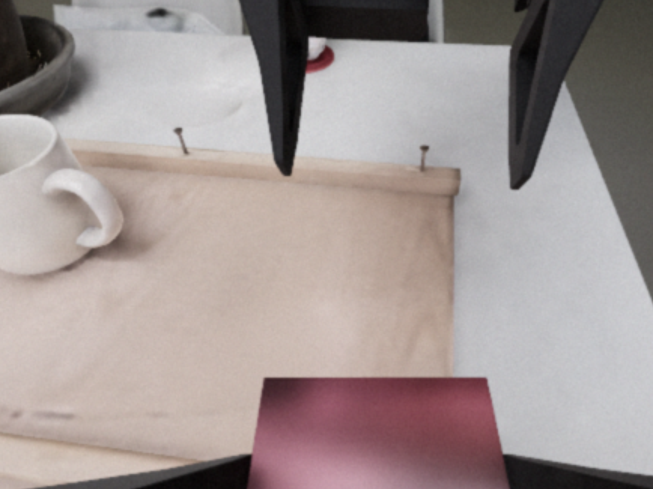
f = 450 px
The white mug seen at (60, 209) has a depth from the camera of 30 cm.
Pointing the fingers straight at the white mug seen at (60, 209) calls for a shift of 20 cm to the left and 8 cm up.
